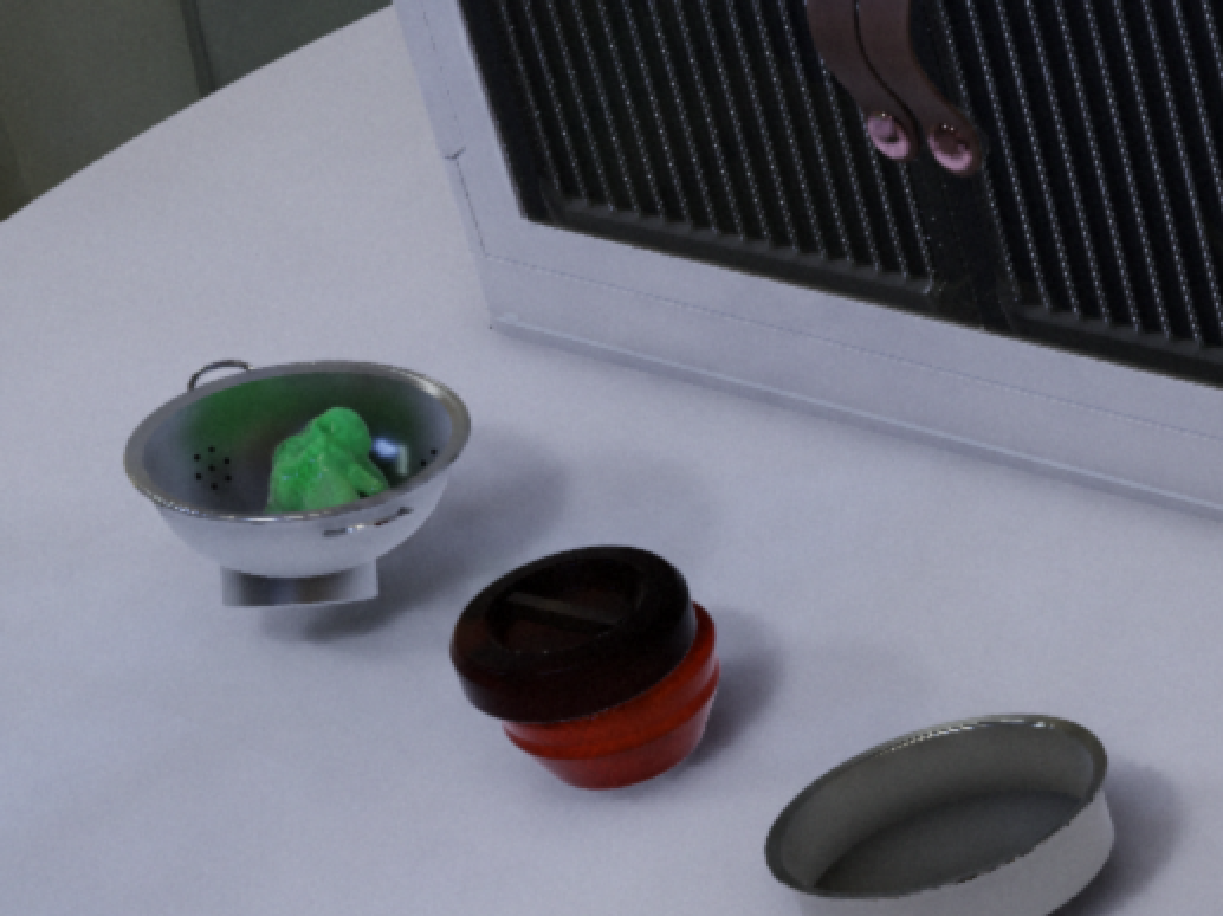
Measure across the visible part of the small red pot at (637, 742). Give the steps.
Physical size ≈ 5.6 cm
Opposite edges: (546, 770), (718, 660)
Apparent size = √((718 − 546)² + (770 − 660)²) = 204 px
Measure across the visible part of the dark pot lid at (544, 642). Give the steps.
Physical size ≈ 6.8 cm
Opposite edges: (456, 672), (690, 594)
Apparent size = √((690 − 456)² + (672 − 594)²) = 247 px
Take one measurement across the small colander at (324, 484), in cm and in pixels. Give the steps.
Physical size ≈ 9.1 cm
Opposite edges: (132, 484), (447, 484)
Apparent size = 447 − 132 = 315 px
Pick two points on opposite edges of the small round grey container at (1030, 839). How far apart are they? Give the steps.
Physical size ≈ 8.4 cm
Opposite edges: (791, 889), (1102, 786)
Apparent size = √((1102 − 791)² + (889 − 786)²) = 328 px
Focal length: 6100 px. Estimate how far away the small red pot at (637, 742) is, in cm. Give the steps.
Distance = focal length × physical size / apparent size = 6100 × 5.6 / 204 = 167.5 cm
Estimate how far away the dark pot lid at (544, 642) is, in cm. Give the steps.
Distance = focal length × physical size / apparent size = 6100 × 6.8 / 247 = 167.9 cm
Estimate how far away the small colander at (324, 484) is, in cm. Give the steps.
Distance = focal length × physical size / apparent size = 6100 × 9.1 / 315 = 176.2 cm
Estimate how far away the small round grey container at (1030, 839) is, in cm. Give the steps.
Distance = focal length × physical size / apparent size = 6100 × 8.4 / 328 = 156.2 cm
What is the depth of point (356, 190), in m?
2.06
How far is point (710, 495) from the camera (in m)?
1.81
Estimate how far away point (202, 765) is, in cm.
175.4
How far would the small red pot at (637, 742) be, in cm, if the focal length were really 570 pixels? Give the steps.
Distance = focal length × physical size / apparent size = 570 × 5.6 / 204 = 15.6 cm
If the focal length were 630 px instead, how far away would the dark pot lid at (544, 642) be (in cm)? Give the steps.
Distance = focal length × physical size / apparent size = 630 × 6.8 / 247 = 17.3 cm
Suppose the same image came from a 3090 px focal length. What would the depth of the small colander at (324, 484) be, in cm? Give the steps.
Distance = focal length × physical size / apparent size = 3090 × 9.1 / 315 = 89.3 cm
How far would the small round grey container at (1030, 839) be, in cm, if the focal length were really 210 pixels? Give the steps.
Distance = focal length × physical size / apparent size = 210 × 8.4 / 328 = 5.4 cm
